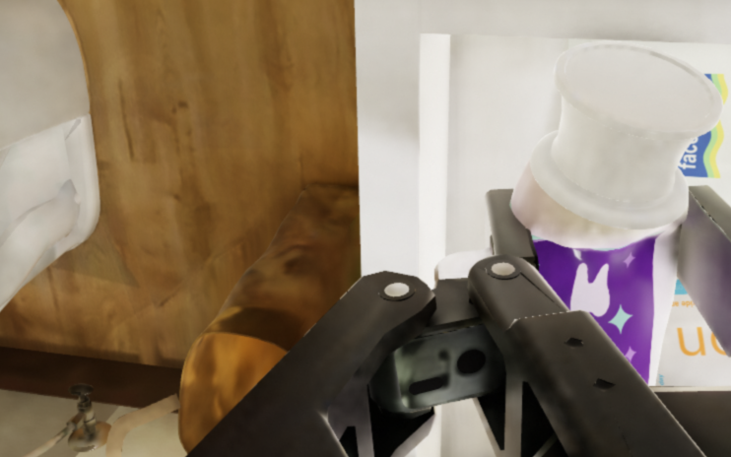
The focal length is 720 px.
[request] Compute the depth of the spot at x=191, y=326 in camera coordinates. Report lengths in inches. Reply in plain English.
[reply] As far as I can tell, the spot at x=191, y=326 is 48.1 inches from the camera.
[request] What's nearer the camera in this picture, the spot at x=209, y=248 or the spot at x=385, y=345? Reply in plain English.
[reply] In this photo, of the spot at x=209, y=248 and the spot at x=385, y=345, the one closer to the camera is the spot at x=385, y=345.
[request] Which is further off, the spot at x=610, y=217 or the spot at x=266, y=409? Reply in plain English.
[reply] Of the two, the spot at x=610, y=217 and the spot at x=266, y=409, the farther is the spot at x=610, y=217.
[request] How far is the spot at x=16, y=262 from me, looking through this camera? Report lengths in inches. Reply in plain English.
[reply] The camera's distance to the spot at x=16, y=262 comes out to 40.3 inches.
